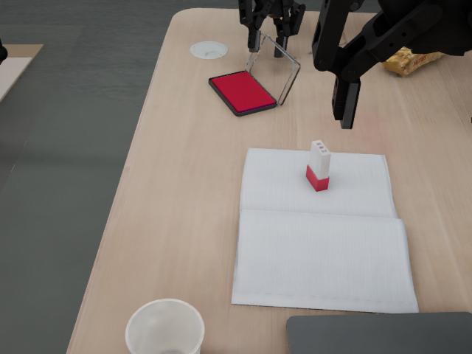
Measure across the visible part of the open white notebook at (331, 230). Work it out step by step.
Actual size ≈ 21.2 cm
Endpoints: (238, 225), (406, 235)
Size in pixels = √((406 - 238)² + (235 - 225)²) = 168 px
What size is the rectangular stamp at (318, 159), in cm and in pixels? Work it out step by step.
Actual size ≈ 7.3 cm
Endpoints: (316, 191), (320, 140)
Size in pixels = √((320 - 316)² + (191 - 140)²) = 51 px
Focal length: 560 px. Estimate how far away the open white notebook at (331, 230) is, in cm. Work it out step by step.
Distance = focal length · actual size / size in pixels = 560 · 21.2 / 168 = 70.7 cm
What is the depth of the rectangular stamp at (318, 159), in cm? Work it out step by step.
Distance = focal length · actual size / size in pixels = 560 · 7.3 / 51 = 80.2 cm
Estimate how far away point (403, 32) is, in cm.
32.2
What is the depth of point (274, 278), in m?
0.669
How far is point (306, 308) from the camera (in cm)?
64.2
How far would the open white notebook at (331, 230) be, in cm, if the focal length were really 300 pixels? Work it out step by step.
Distance = focal length · actual size / size in pixels = 300 · 21.2 / 168 = 37.9 cm
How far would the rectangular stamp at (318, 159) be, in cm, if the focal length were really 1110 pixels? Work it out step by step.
Distance = focal length · actual size / size in pixels = 1110 · 7.3 / 51 = 158.9 cm
